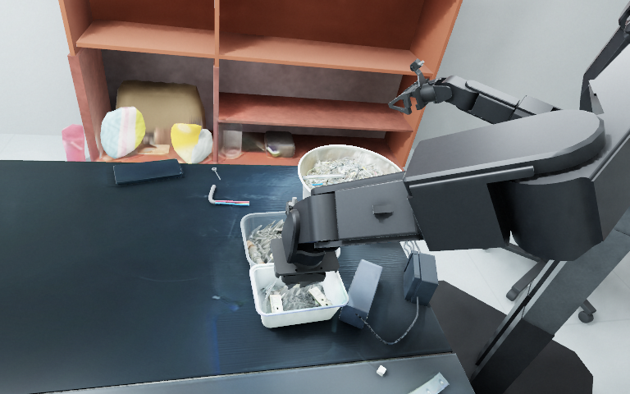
**Question:** what is distance of the black phone at [133, 171] to the camera
(in metres) Number only.
**Answer:** 0.999

**Question:** What's the distance to the translucent plastic tub at [267, 219] from the camera position (metres)? Number only.
**Answer:** 0.891

**Question:** Tell me the distance from the camera to the black power adaptor at [419, 264]. (in metres) Number only.
**Answer:** 0.812

**Question:** Report the point-to-point distance between the black phone at [133, 171] and the large round bowl at [314, 154]. (in metres) Number only.
**Answer:** 0.458

**Question:** If I'm looking through this camera, how far away is pixel [321, 103] (metres)? Number only.
**Answer:** 2.417

**Question:** Say whether the large round bowl at [314, 154] is located less than 0.48 meters from the camera that shot this. Write 1 for yes and 0 for no.
**Answer:** 0

**Question:** Of the two, the dark blue-grey box at [361, 289] and pixel [367, 235], which one is farther back?
**Answer:** dark blue-grey box at [361, 289]

